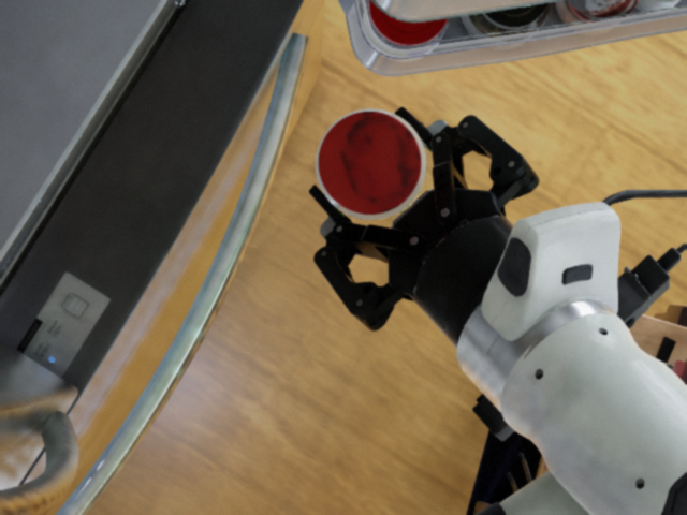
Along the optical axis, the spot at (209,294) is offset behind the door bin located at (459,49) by 0.2 meters.
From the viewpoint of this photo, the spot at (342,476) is 2.4 meters away.
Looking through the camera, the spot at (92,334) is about 1.5 meters away.
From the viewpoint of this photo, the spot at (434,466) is 2.4 meters away.
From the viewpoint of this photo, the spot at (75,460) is 1.2 meters away.
